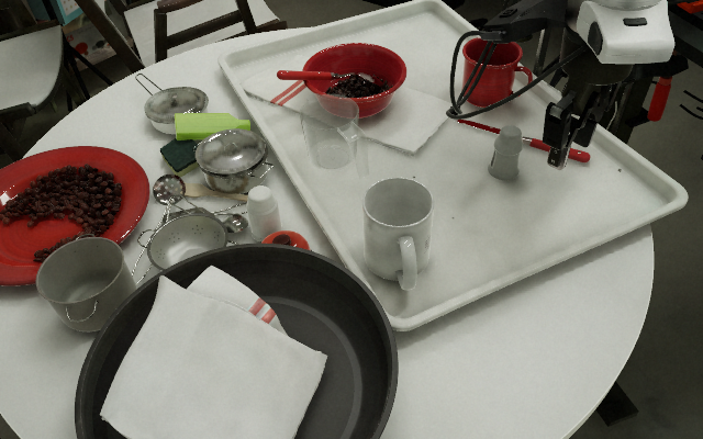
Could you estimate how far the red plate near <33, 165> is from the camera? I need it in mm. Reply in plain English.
Approximately 857 mm.
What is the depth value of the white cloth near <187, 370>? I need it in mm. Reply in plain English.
534 mm.
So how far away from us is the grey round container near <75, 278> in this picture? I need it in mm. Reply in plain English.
Around 713 mm.
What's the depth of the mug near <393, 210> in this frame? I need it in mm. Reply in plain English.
Roughly 729 mm.
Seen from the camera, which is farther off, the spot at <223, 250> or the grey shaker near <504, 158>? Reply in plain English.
The more distant is the grey shaker near <504, 158>.
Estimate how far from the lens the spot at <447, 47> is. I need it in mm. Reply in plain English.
Its depth is about 1068 mm.
